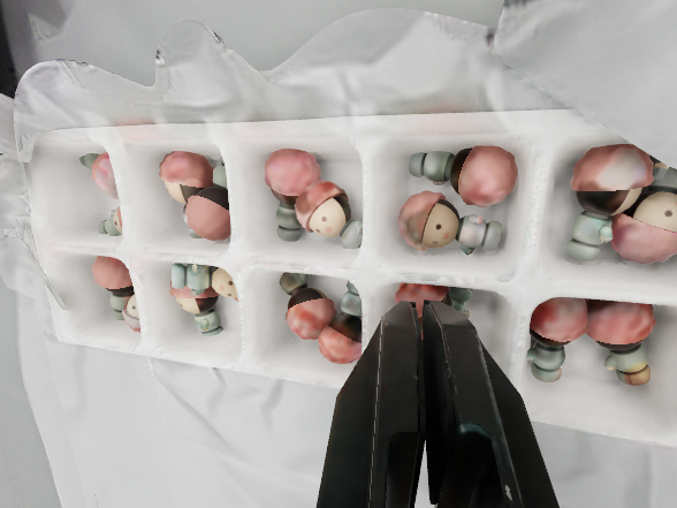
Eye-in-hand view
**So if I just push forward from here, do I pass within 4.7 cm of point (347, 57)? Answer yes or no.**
no

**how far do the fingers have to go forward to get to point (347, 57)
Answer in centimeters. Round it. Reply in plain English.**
The approach-axis offset between the TCP and point (347, 57) is 2 cm.

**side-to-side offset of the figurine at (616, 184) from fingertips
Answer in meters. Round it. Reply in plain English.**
The lateral move that lines the hand up with the figurine at (616, 184) is 0.05 m to the right.

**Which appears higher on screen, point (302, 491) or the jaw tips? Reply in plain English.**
In the image, the jaw tips appear higher than point (302, 491).

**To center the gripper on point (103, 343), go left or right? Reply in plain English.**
In the photo, point (103, 343) is found to the left of the gripper.

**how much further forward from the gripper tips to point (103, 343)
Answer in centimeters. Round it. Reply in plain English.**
In the gripper's forward direction, the gap from the tips to point (103, 343) measures 2 cm.

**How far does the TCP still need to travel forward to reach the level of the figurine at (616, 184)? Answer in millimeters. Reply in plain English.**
To be level with the figurine at (616, 184), the gripper must still advance 9 mm.

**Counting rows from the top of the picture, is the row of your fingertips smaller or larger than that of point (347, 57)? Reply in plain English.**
The row number is larger for the fingertips.

